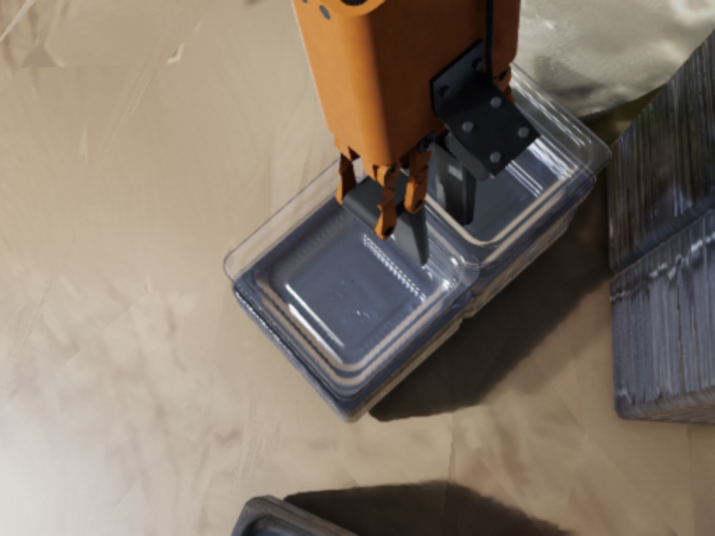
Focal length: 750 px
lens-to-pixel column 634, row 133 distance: 53cm
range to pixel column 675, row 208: 45cm
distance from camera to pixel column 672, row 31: 48cm
